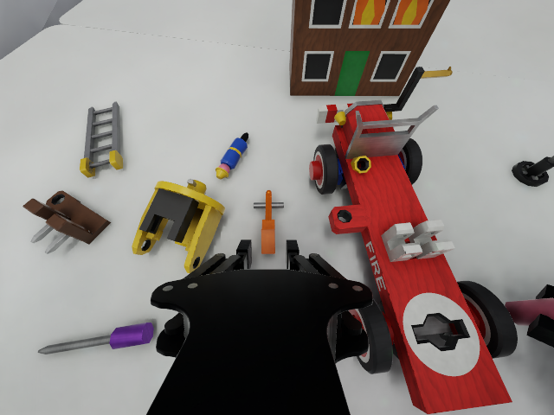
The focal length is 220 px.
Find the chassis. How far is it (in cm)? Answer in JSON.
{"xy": [459, 381], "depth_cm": 12.2}
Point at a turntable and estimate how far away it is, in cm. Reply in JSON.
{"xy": [182, 207], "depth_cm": 16.4}
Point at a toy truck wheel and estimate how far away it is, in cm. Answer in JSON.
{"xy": [329, 170], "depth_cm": 19.1}
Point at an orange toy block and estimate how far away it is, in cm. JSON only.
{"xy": [269, 250], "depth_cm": 19.1}
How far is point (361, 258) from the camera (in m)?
0.199
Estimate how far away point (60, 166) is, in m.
0.249
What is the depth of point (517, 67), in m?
0.336
